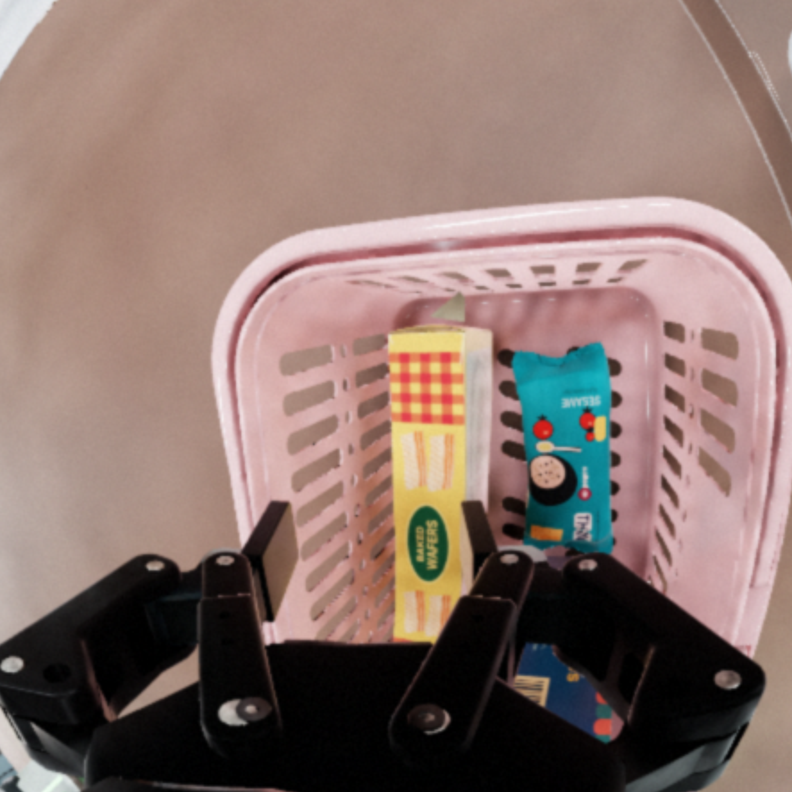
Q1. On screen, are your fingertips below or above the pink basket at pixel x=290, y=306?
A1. Below

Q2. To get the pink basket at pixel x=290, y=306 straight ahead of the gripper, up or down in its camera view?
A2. up

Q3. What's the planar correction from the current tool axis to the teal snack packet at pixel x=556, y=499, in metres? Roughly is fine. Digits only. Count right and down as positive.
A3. (+0.09, +0.03)

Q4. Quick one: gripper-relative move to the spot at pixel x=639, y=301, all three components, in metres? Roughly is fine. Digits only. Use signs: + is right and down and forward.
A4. (+0.14, -0.07, +0.11)

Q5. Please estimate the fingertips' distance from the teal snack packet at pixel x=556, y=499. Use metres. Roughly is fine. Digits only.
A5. 0.14

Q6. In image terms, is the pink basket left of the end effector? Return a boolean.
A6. True

